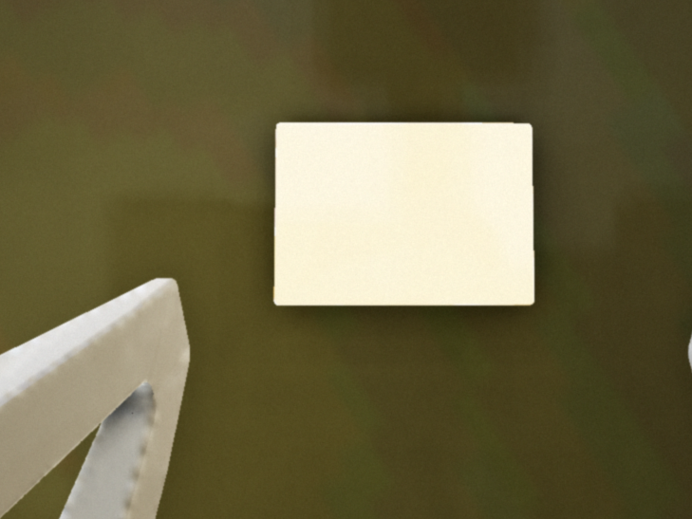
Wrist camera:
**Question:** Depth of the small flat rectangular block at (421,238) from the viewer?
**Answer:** 0.130 m.

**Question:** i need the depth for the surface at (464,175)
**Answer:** 0.129 m.

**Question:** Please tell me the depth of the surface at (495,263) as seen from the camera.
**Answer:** 0.129 m.

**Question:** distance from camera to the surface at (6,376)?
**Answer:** 0.065 m.

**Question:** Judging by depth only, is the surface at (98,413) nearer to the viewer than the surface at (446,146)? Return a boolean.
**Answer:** True

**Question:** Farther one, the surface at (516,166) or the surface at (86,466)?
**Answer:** The surface at (516,166).

